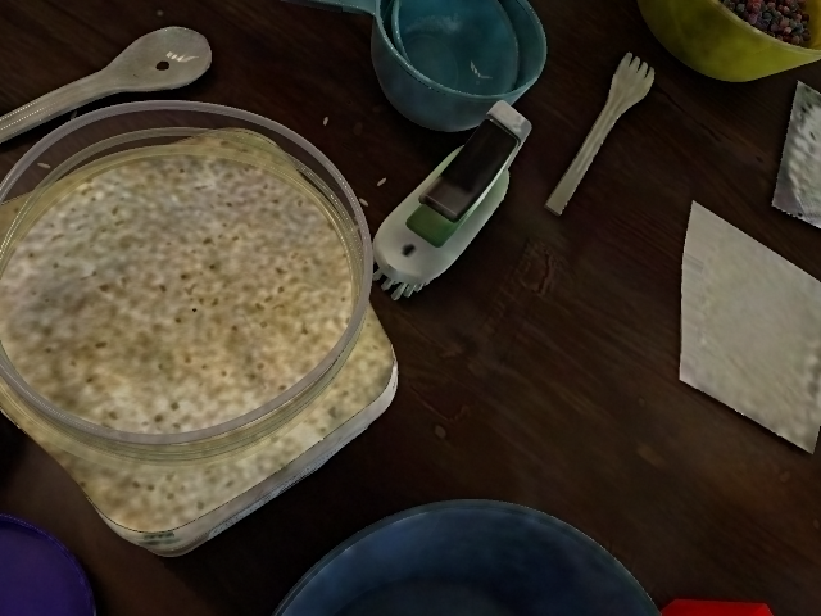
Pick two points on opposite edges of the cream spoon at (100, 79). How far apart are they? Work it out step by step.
True size ≈ 9.0 cm
Edges: (31, 101), (208, 46)
Apparent size = √((208 - 31)² + (101 - 46)²) = 185 px
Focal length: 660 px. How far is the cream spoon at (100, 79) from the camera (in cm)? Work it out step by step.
Depth = focal length · true size / apparent size = 660 · 9.0 / 185 = 32.1 cm
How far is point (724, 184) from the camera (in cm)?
43.6
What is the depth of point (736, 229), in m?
0.42
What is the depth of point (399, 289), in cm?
32.5
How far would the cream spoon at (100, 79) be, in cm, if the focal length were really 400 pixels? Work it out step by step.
Depth = focal length · true size / apparent size = 400 · 9.0 / 185 = 19.5 cm
